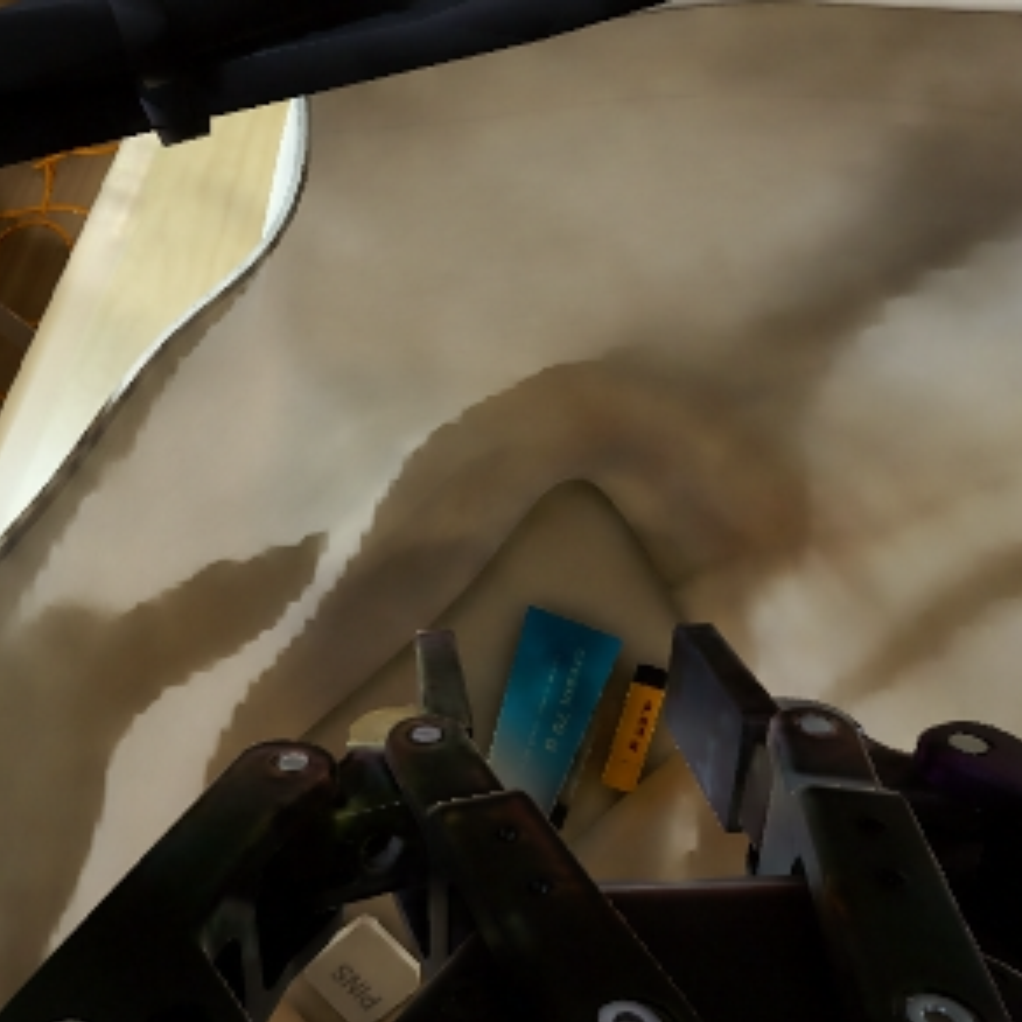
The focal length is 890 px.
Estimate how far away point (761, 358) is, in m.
0.192
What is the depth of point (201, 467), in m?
0.183
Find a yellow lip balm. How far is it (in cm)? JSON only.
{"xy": [645, 698], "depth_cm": 42.4}
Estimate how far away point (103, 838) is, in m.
0.226
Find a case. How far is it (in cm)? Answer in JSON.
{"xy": [348, 985], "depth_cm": 41.0}
